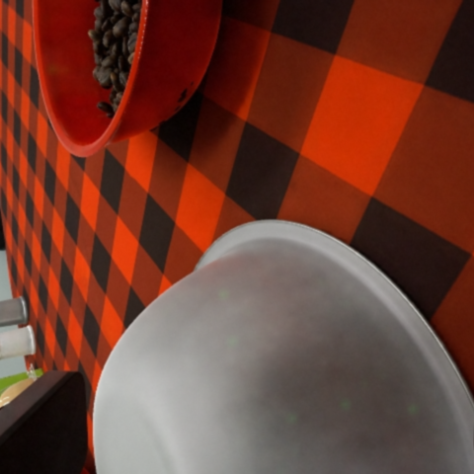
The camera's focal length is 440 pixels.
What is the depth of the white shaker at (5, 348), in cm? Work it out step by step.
Real size ≈ 3.6 cm
Opposite edges: (2, 333), (7, 358)
Size in pixels = √((7 − 2)² + (358 − 333)²) = 25 px
Depth = focal length × real size / size in pixels = 440 × 3.6 / 25 = 63.4 cm
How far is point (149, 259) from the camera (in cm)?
30.7
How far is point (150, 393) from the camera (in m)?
0.15
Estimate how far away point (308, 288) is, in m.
0.16
